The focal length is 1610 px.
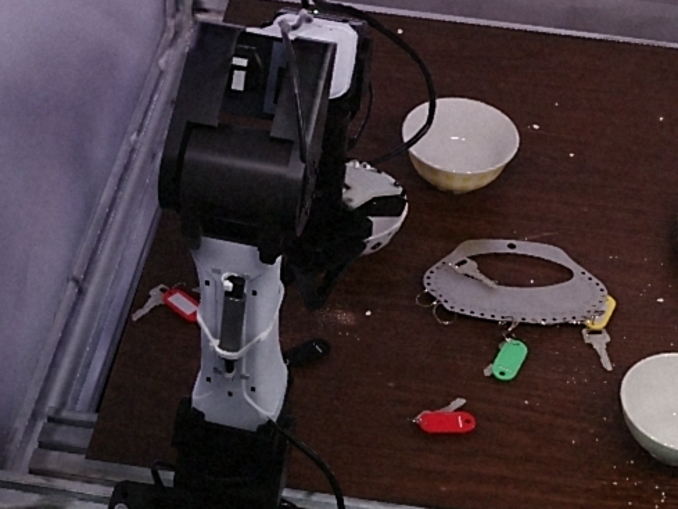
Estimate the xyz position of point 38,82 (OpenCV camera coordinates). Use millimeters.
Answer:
(-257, -147, 1370)

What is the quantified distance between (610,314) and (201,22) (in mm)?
625

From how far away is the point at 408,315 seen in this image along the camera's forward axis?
1504 mm

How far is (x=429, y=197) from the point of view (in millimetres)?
1627

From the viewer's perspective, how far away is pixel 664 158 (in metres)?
1.693

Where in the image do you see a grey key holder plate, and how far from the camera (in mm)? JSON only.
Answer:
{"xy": [505, 303], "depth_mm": 1511}

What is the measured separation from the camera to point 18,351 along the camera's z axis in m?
1.428

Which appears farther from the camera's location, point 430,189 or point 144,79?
point 144,79

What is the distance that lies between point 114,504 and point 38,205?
11.50 inches

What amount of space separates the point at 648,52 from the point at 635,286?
0.385 m

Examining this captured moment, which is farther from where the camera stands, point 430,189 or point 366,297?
point 430,189

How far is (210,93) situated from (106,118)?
2.175ft

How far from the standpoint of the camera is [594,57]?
181.5cm

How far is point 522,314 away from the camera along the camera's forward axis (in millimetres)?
1501

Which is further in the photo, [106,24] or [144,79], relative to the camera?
[144,79]

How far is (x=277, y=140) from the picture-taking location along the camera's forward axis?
1013 millimetres

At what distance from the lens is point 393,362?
1.459 m

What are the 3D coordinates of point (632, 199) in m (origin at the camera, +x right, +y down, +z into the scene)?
(0.297, -0.056, 1.643)
